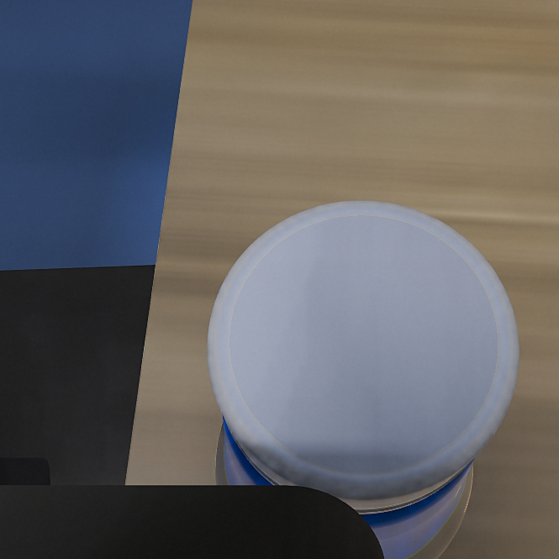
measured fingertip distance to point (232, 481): 5.0 centimetres.
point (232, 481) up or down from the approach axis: Down.
